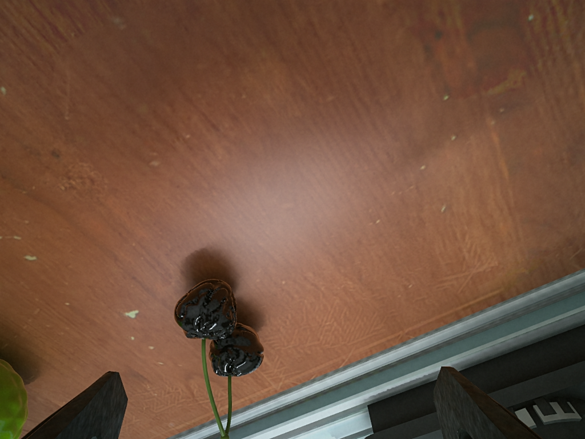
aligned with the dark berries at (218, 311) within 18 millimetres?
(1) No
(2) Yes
1
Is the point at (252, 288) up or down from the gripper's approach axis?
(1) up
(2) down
2
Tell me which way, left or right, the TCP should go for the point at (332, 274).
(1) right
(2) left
1
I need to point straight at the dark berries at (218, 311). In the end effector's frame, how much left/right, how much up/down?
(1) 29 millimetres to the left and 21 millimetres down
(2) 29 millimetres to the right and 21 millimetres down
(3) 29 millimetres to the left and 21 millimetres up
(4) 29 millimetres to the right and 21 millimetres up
1
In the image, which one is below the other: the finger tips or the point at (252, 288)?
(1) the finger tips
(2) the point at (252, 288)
1
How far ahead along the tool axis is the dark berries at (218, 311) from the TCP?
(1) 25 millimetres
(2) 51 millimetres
2
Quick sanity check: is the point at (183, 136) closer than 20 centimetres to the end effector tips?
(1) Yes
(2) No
1
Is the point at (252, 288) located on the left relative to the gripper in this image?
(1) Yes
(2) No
1
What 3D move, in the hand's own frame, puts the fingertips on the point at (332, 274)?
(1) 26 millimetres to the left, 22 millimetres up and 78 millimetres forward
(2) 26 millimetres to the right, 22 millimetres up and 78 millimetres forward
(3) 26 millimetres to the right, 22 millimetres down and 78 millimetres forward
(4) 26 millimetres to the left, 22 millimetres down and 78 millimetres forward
3
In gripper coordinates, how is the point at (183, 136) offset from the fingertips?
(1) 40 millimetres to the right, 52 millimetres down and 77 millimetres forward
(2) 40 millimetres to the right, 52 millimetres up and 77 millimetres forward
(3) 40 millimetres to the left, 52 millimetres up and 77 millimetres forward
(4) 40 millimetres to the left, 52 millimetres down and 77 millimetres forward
3
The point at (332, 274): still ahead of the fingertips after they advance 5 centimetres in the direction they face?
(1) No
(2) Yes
2
